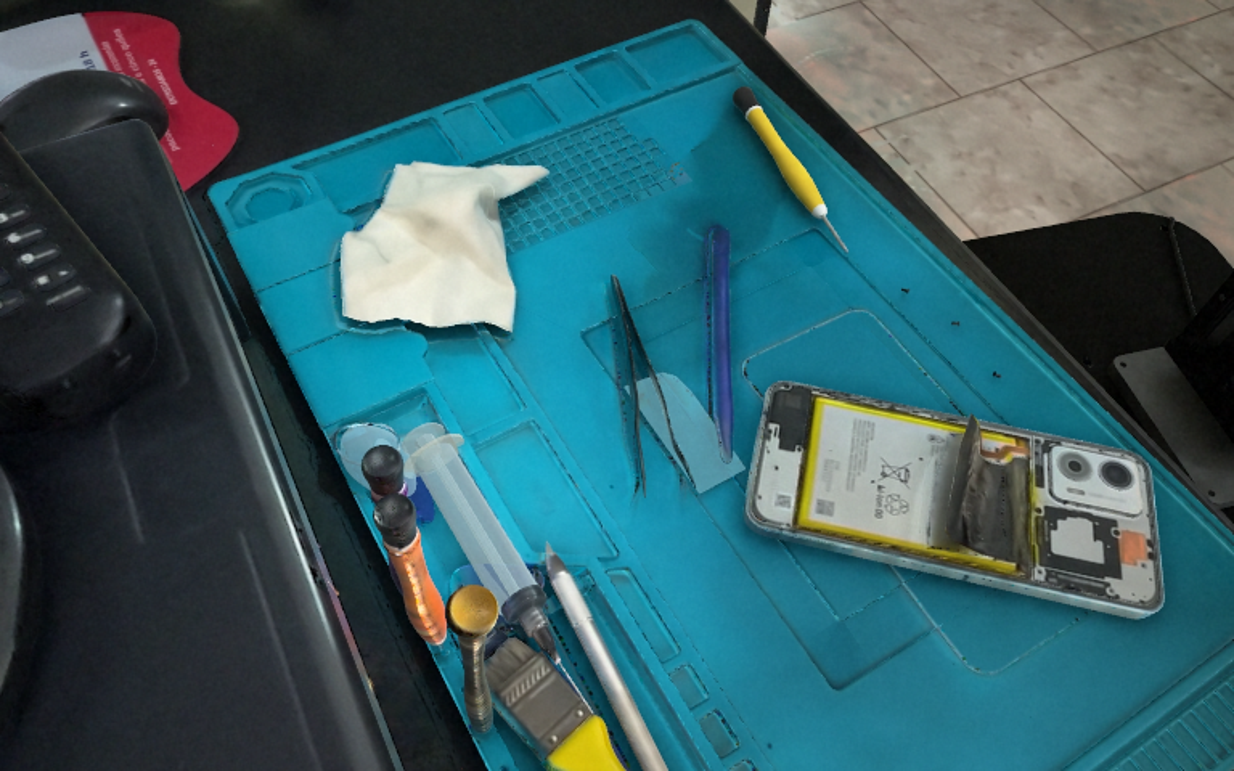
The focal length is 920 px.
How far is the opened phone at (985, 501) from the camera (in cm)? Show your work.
Actual size ≈ 16.4 cm
Edges: (753, 449), (1158, 540)
Size in the image = √((1158 - 753)² + (540 - 449)²) = 415 px
Distance = focal length × actual size / size in the image = 920 × 16.4 / 415 = 36.4 cm
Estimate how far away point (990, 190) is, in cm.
151.6
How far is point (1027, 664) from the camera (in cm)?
35.0
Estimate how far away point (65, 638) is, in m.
0.242
